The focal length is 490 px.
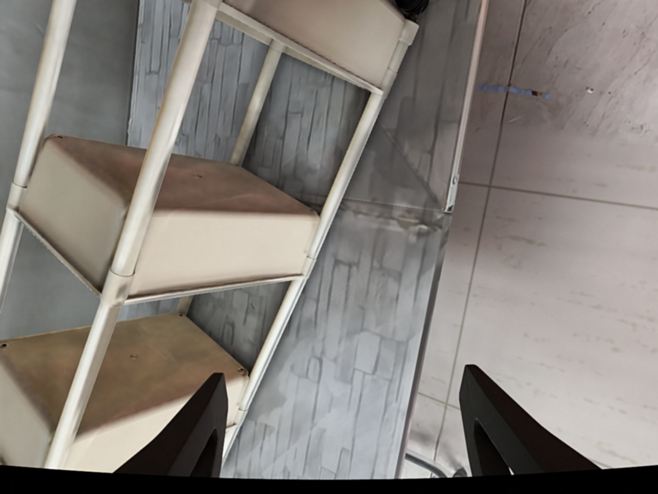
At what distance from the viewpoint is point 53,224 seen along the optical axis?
15.94 inches

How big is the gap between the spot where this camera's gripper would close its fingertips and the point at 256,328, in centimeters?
50.4

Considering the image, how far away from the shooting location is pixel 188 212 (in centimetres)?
38.9

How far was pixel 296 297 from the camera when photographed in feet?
1.91

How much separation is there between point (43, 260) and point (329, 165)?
0.45 metres

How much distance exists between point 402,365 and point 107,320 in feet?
0.98

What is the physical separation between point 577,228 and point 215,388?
862 millimetres

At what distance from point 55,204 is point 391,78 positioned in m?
0.34

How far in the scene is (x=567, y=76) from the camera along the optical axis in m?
0.85

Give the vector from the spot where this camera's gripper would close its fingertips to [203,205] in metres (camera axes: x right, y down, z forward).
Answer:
(-0.110, -0.074, 0.269)

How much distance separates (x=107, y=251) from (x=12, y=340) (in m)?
0.22

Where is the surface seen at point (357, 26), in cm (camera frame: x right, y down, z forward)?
(2.5, -19.4, 43.1)

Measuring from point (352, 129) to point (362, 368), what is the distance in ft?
0.88

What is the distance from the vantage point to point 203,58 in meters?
0.67

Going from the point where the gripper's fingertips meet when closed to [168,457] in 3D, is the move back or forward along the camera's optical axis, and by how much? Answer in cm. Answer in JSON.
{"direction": "back", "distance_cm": 4.3}

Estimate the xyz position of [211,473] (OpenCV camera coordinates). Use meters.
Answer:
(-0.030, 0.058, 0.126)

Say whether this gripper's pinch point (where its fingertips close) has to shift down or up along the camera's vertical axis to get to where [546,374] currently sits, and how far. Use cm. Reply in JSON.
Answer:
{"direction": "down", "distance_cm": 19.2}

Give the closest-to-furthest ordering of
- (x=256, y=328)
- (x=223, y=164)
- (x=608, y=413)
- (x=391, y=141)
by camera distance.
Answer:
(x=391, y=141)
(x=223, y=164)
(x=256, y=328)
(x=608, y=413)

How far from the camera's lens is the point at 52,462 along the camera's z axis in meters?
0.41

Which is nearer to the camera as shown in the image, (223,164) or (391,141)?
(391,141)

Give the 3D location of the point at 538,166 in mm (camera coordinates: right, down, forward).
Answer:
(378, -145, 885)

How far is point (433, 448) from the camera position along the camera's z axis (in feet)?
3.30

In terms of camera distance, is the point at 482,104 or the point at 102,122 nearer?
the point at 102,122

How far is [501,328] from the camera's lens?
927 mm

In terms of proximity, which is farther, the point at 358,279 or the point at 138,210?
the point at 358,279

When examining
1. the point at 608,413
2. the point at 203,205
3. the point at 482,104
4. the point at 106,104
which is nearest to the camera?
the point at 203,205

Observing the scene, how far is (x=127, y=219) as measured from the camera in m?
0.34
